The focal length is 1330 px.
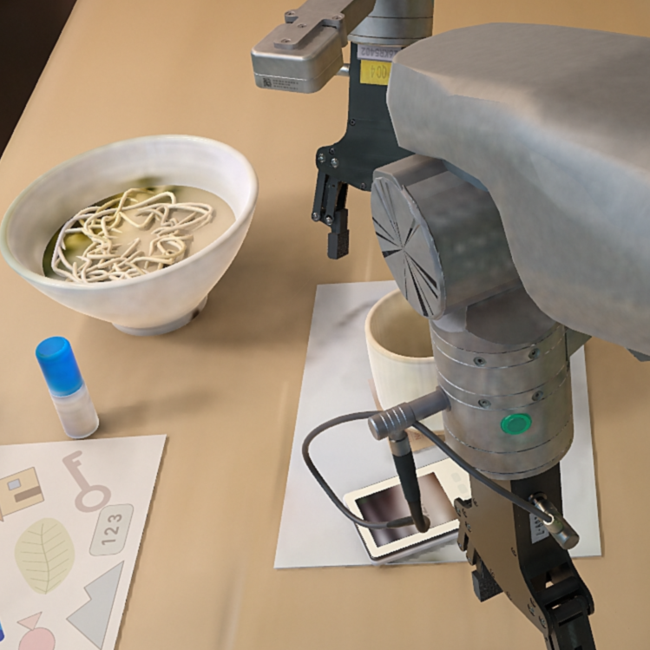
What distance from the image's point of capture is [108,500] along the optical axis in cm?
92.8

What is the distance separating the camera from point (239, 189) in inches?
41.86

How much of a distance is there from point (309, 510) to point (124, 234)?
306mm

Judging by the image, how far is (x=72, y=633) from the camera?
84.1cm

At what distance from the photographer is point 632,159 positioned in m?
0.37

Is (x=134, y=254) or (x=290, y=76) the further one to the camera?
(x=134, y=254)

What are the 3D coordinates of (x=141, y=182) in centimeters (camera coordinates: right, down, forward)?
(-15.5, -12.0, 111.9)

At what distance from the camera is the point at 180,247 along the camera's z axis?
1.03 m

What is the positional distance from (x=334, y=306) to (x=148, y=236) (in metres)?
0.16

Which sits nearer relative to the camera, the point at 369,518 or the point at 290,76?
the point at 290,76

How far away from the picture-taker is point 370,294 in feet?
3.48

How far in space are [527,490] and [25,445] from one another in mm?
511

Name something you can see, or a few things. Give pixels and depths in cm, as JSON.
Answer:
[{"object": "white bowl", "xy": [115, 216], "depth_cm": 108.6}, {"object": "small blue capped cylinder", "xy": [79, 419], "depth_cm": 97.3}]

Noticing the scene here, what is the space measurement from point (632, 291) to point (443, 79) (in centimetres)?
11.5

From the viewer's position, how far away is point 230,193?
1.08m

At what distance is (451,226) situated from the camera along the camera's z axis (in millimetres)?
479

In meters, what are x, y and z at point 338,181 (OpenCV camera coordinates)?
(0.009, -0.098, 0.907)
